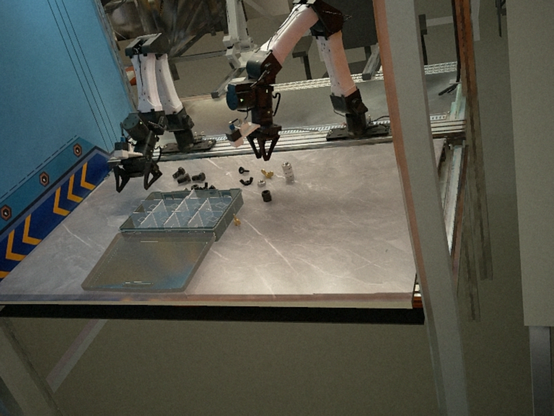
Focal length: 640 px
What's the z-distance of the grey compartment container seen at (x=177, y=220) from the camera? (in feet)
It's roughly 5.7 ft from the lens.
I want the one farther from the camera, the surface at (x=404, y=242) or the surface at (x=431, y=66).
The surface at (x=431, y=66), it's more distant.
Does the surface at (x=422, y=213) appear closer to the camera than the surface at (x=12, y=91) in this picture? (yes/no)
Yes
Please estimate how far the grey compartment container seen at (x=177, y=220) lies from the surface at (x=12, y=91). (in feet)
Straight line: 2.2 ft.
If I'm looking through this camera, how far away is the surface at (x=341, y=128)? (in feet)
Around 6.8 ft.
